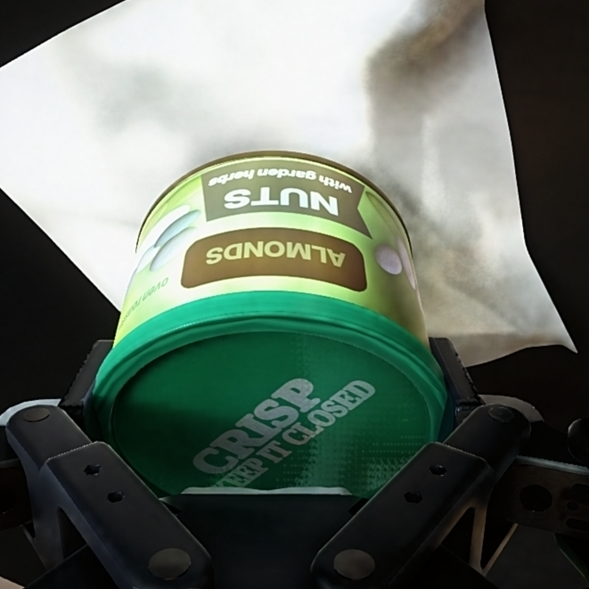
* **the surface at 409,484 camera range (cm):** 12
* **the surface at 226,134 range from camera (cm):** 20
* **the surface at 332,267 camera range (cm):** 16
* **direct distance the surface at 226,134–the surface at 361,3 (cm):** 6
